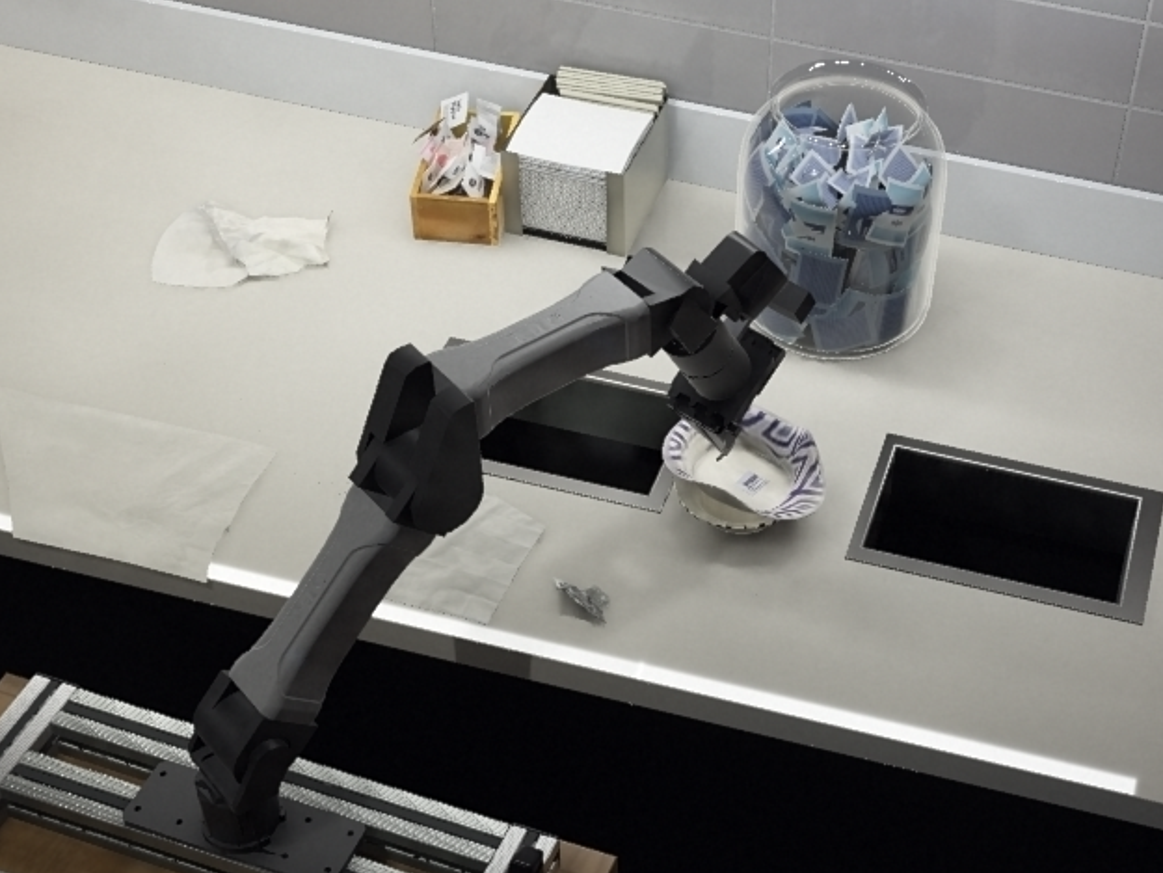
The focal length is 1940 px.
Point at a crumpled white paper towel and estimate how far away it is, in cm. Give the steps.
Position in the image: (274, 244)
Edges: (160, 240), (327, 253)
Span in the image = √((327 - 160)² + (253 - 240)²) = 168 px
Physical span ≈ 18.4 cm
Distance = focal length × physical span / span in the image = 1940 × 18.4 / 168 = 212.5 cm
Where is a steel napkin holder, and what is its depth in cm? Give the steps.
Position in the image: (605, 188)
Edges: (571, 243), (598, 72)
Span in the image = √((598 - 571)² + (243 - 72)²) = 173 px
Physical span ≈ 20.3 cm
Distance = focal length × physical span / span in the image = 1940 × 20.3 / 173 = 227.6 cm
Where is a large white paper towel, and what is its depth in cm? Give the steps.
Position in the image: (155, 520)
Edges: (3, 462), (235, 513)
Span in the image = √((235 - 3)² + (513 - 462)²) = 238 px
Physical span ≈ 23.7 cm
Distance = focal length × physical span / span in the image = 1940 × 23.7 / 238 = 193.2 cm
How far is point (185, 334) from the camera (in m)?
2.022
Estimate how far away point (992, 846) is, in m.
1.864
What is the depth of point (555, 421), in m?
2.069
